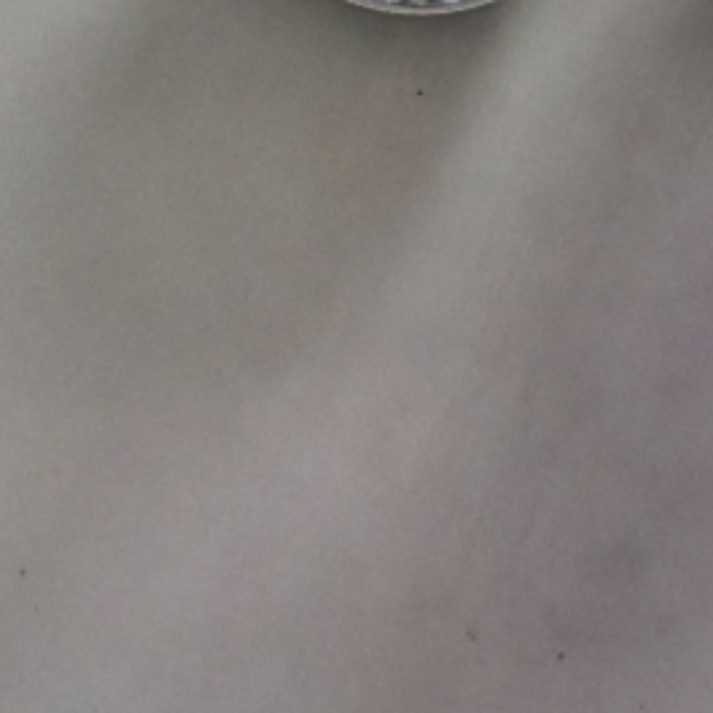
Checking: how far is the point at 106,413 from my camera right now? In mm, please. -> approximately 892 millimetres
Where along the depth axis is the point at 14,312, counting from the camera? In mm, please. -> approximately 896 millimetres
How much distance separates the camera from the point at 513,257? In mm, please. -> approximately 895 millimetres
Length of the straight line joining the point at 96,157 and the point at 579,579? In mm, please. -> approximately 223 millimetres
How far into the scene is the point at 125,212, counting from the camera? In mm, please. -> approximately 899 millimetres
